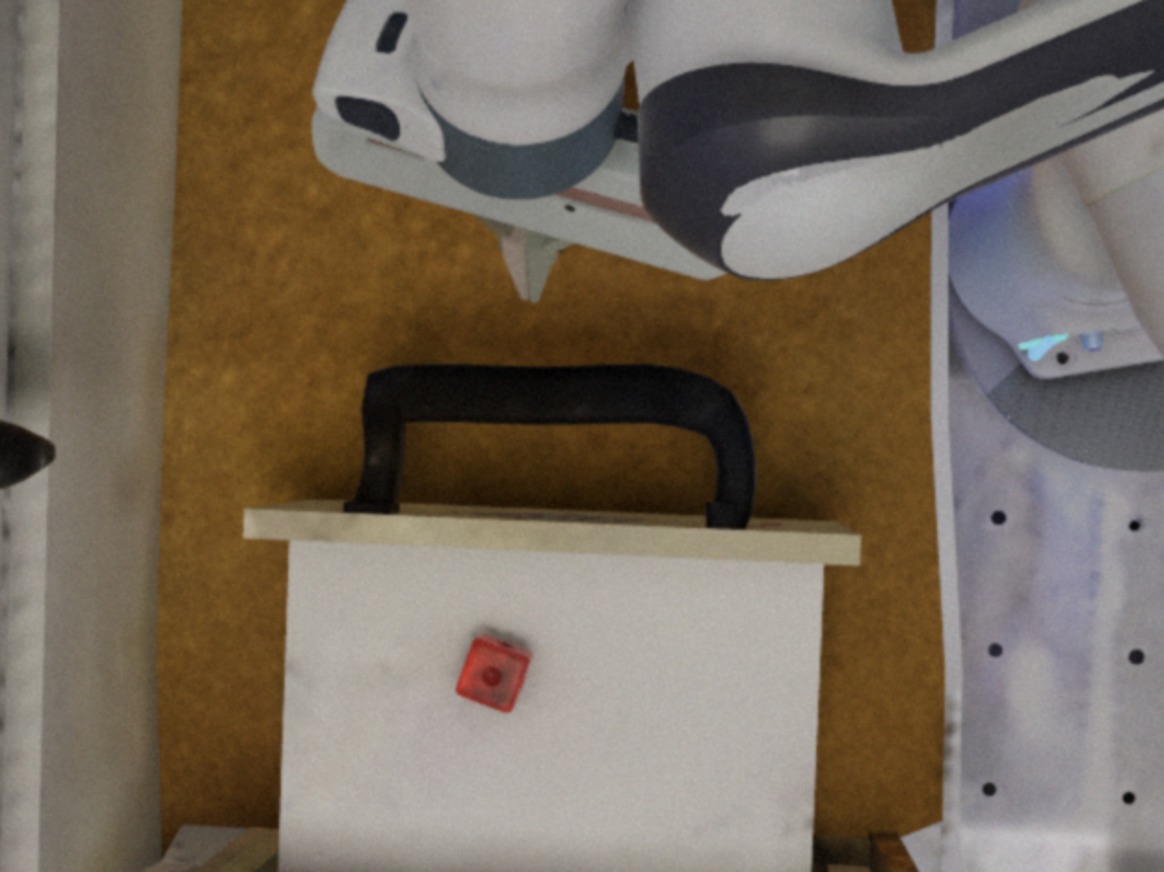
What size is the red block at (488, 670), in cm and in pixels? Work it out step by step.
True span ≈ 3.4 cm
Opposite edges: (465, 662), (524, 684)
Span in the image = sqrt((524 - 465)^2 + (684 - 662)^2) = 63 px
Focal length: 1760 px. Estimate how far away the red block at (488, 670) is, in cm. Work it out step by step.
Distance = focal length * true span / span in the image = 1760 * 3.4 / 63 = 95.0 cm
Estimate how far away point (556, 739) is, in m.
0.988
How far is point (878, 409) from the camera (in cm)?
108.2
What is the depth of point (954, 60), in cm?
58.8
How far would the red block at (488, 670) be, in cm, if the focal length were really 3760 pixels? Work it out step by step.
Distance = focal length * true span / span in the image = 3760 * 3.4 / 63 = 202.9 cm
